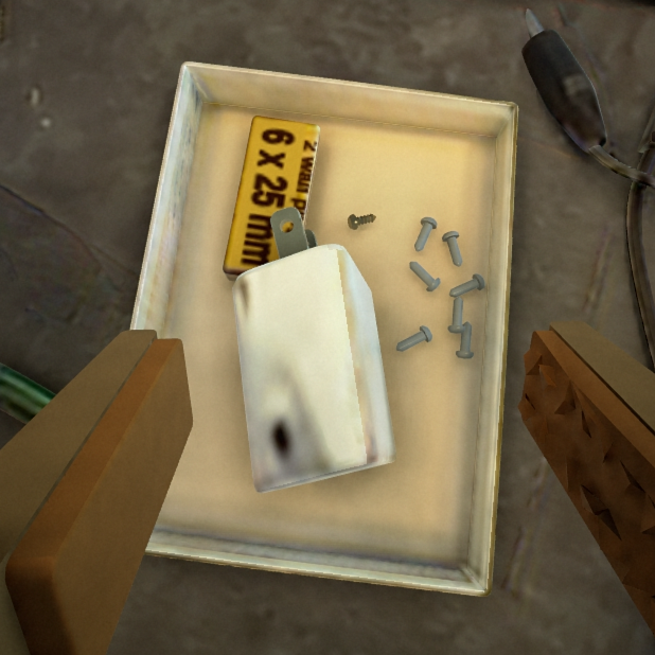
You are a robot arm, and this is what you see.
Q1. Find the depth of the white phone charger located at (347, 423).
A1. approximately 9.3 cm

Q2. Find the depth of the spot at (523, 160).
A2. approximately 14.6 cm

Q3. Find the depth of the spot at (232, 134).
A3. approximately 14.4 cm

Q4. Find the depth of the spot at (121, 320).
A4. approximately 13.7 cm

Q5. Find the depth of the spot at (448, 160).
A5. approximately 14.4 cm

